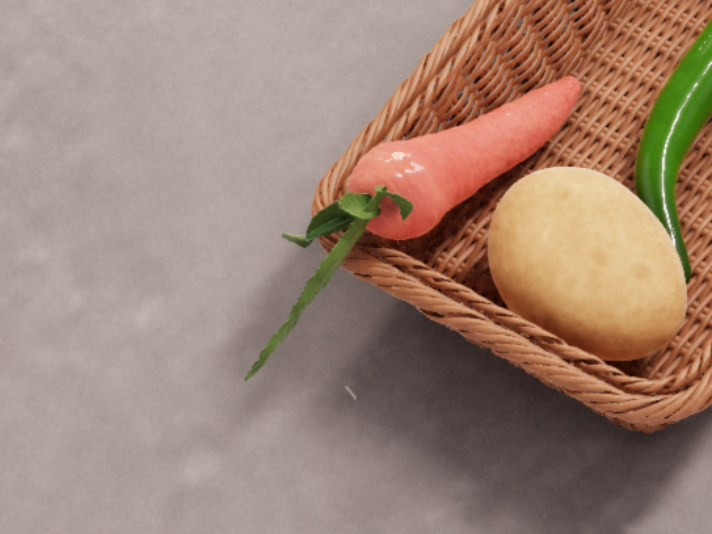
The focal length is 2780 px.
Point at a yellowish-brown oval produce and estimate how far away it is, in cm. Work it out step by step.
Position in the image: (577, 290)
Edge pixels: (496, 207), (684, 316)
Apparent size = sqrt((684 - 496)^2 + (316 - 207)^2) = 217 px
Physical size: about 9.0 cm
Distance from the camera = focal length * physical size / apparent size = 2780 * 9.0 / 217 = 115.3 cm
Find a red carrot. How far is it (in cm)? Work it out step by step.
Position in the image: (458, 163)
Edge pixels: (358, 163), (416, 237)
Apparent size = sqrt((416 - 358)^2 + (237 - 163)^2) = 94 px
Physical size: about 3.9 cm
Distance from the camera = focal length * physical size / apparent size = 2780 * 3.9 / 94 = 115.3 cm
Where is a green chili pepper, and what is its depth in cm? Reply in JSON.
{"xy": [679, 108], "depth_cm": 120.6}
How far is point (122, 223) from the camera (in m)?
1.240
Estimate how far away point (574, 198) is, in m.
1.139
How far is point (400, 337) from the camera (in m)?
1.195
